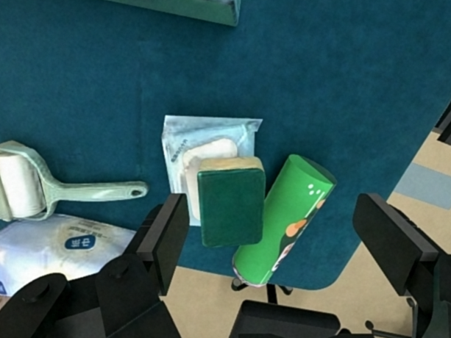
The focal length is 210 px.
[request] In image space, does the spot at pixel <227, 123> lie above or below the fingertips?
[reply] Above.
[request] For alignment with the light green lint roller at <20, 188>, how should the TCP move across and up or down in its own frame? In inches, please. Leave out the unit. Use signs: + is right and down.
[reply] (-12.6, 3.5)
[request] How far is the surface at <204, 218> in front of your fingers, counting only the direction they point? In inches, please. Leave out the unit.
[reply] 3.9
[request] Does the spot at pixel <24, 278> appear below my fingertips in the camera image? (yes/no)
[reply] Yes.
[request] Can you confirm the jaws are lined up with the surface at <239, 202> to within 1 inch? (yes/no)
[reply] No.
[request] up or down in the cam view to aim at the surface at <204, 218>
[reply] down
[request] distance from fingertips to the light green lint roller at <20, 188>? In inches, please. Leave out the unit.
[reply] 14.4
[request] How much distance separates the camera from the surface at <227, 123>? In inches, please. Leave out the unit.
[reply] 9.7
